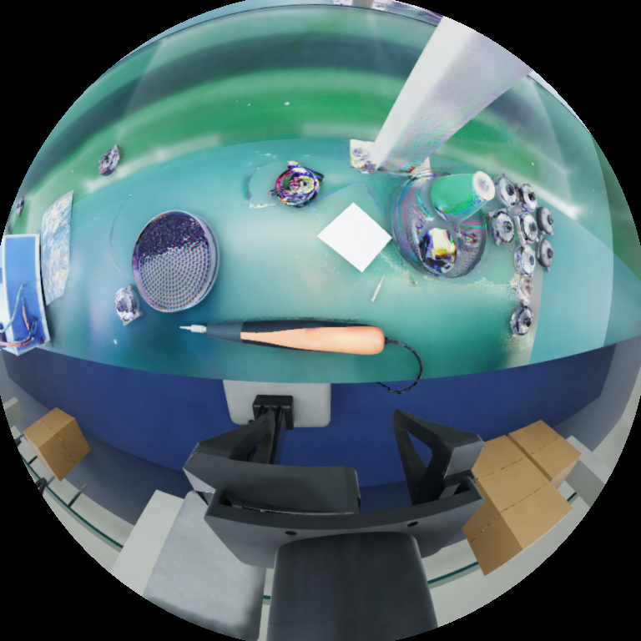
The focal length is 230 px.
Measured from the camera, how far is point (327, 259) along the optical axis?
256 mm

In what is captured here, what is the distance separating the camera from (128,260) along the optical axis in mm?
245

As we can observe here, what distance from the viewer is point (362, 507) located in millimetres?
1396

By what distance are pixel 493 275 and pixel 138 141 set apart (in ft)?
1.97

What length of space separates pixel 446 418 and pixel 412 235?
1394 mm

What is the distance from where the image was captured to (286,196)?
0.23 metres

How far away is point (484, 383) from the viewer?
1.16 m

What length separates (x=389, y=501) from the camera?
4.568 ft

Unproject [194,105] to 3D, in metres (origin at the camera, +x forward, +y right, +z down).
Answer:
(0.194, -0.191, -0.327)

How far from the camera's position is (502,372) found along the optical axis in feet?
3.77

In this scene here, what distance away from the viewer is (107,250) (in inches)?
9.37

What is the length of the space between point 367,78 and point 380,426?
1424 millimetres

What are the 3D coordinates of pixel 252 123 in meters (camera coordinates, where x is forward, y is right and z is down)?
(0.211, -0.090, -0.262)

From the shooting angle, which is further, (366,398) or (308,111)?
(366,398)

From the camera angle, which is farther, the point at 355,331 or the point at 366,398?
the point at 366,398

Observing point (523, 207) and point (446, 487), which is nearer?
point (446, 487)

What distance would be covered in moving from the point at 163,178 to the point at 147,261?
0.12 meters
